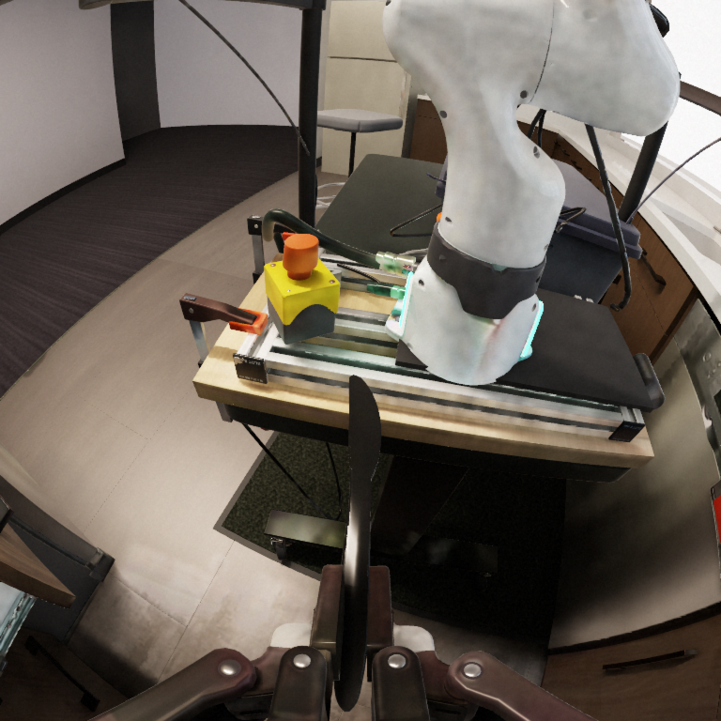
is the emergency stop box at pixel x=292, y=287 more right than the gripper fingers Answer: Nope.
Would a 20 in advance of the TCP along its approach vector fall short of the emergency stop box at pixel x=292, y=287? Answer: Nope.
